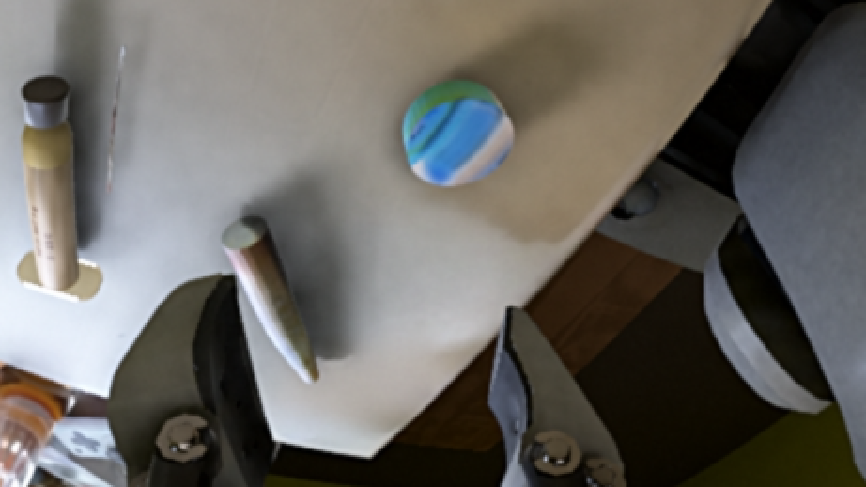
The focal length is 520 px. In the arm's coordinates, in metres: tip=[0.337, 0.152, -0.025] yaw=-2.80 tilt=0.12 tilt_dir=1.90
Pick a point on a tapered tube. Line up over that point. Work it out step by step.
Tapered tube: at (280, 311)
Where the gripper would land: (375, 163)
Error right in the image ≈ -0.038 m
Error up in the image ≈ -0.056 m
Image right, in the arm's axes = (cos(yaw), sin(yaw)) = (cos(-2.80), sin(-2.80)) = (-0.942, -0.335)
Image up, in the arm's axes = (-sin(yaw), cos(yaw)) = (0.335, -0.942)
Move = error right × image right + error up × image up = -0.038 × (-0.942, -0.335) + (-0.056) × (0.335, -0.942) = (0.017, 0.065) m
Target = tip + move = (0.337, 0.152) + (0.017, 0.065) = (0.354, 0.217) m
Length of the move = √(0.017² + 0.065²) = 0.067 m
Lined up already (within 0.02 m)? 0.067 ≥ 0.02, so no
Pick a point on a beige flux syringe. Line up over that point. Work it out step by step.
Beige flux syringe: at (47, 149)
Where the gripper would land: (375, 163)
Error right in the image ≈ -0.106 m
Error up in the image ≈ 0.025 m
Image right, in the arm's axes = (cos(yaw), sin(yaw)) = (cos(-2.80), sin(-2.80)) = (-0.942, -0.335)
Image up, in the arm's axes = (-sin(yaw), cos(yaw)) = (0.335, -0.942)
Move = error right × image right + error up × image up = -0.106 × (-0.942, -0.335) + 0.025 × (0.335, -0.942) = (0.108, 0.012) m
Target = tip + move = (0.337, 0.152) + (0.108, 0.012) = (0.445, 0.164) m
Length of the move = √(0.108² + 0.012²) = 0.109 m
Lined up already (within 0.02 m)? 0.109 ≥ 0.02, so no
